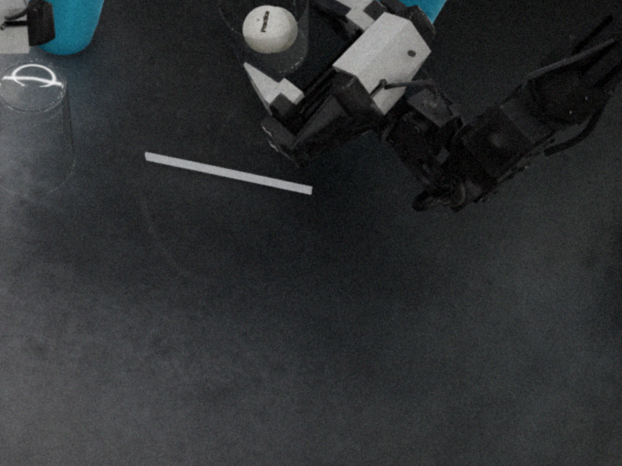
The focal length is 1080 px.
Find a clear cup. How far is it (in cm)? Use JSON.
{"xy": [21, 99], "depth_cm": 82.7}
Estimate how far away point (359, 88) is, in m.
0.75
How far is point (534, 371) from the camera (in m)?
0.84
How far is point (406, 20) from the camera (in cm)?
75.6
